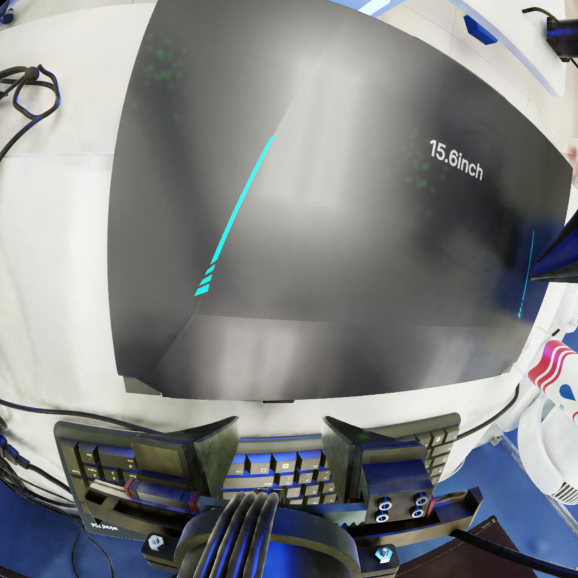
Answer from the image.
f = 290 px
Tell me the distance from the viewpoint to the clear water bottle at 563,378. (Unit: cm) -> 20.1 centimeters
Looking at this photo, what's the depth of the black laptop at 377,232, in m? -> 0.144 meters
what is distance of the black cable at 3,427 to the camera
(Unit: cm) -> 14.6 centimeters
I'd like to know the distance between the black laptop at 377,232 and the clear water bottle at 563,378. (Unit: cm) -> 28.5 centimeters
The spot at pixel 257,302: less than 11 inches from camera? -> Yes
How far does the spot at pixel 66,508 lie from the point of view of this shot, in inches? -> 9.5 inches
